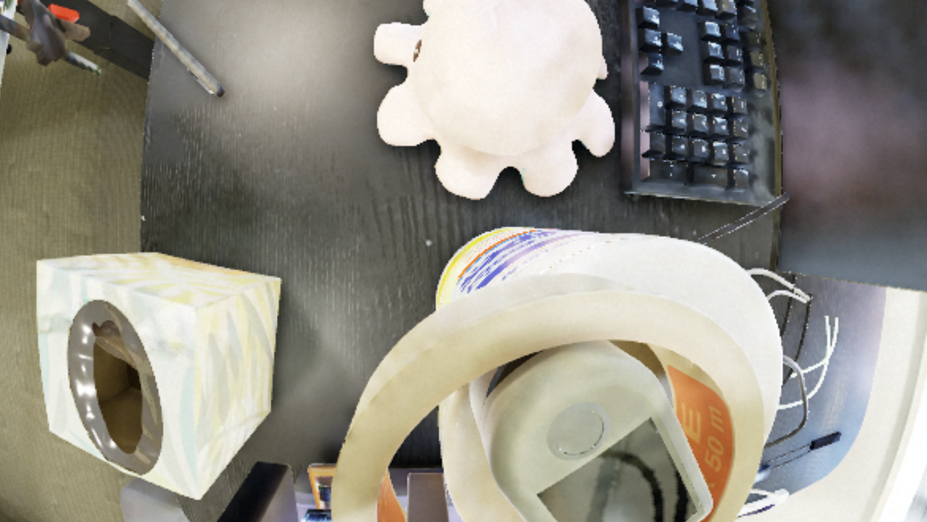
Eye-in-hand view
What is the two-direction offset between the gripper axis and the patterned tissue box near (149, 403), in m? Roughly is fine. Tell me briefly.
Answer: Shift 0.13 meters left and 0.04 meters down.
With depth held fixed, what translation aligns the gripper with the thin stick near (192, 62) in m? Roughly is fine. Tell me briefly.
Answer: About 0.17 meters left and 0.18 meters up.
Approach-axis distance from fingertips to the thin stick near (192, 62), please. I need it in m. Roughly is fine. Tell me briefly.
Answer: Something like 0.22 meters.
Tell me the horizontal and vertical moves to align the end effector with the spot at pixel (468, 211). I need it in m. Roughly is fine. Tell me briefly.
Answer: Just 0.05 meters right and 0.06 meters up.
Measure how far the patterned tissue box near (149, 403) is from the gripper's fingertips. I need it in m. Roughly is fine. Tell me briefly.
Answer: Approximately 0.17 meters.
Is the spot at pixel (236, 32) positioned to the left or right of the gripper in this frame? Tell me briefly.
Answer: Hmm, left.
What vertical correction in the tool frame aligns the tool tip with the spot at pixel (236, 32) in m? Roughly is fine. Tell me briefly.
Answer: The spot at pixel (236, 32) is 0.21 meters up.
